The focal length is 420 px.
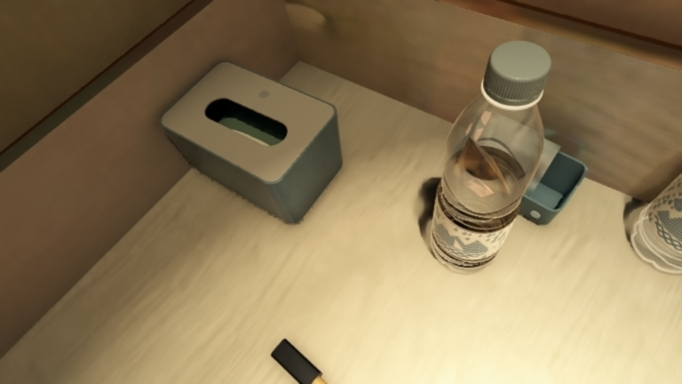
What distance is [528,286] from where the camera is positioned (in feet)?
1.245

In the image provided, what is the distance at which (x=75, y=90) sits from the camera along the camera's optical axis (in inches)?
14.41

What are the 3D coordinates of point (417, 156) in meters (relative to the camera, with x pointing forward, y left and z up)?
(0.469, -0.087, 0.040)

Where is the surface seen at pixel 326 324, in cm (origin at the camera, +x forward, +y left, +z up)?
(38.4, 1.4, -12.2)

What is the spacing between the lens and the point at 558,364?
344mm

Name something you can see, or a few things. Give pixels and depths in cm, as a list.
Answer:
- blue grey tissue box [311,184]: 41.8 cm
- bottle [466,232]: 31.7 cm
- rod [283,355]: 36.0 cm

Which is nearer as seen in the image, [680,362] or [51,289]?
[680,362]

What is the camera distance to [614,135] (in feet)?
1.221

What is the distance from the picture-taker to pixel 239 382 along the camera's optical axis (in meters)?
0.366

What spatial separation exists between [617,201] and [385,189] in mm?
230

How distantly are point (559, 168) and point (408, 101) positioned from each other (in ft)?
0.614

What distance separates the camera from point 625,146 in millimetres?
374

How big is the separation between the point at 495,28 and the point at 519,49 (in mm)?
166

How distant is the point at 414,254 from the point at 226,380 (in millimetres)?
207

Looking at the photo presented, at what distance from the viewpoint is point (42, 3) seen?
1.038 ft

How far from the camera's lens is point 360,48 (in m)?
0.485

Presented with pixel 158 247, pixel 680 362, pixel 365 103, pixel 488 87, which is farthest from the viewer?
pixel 365 103

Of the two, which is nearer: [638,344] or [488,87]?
[488,87]
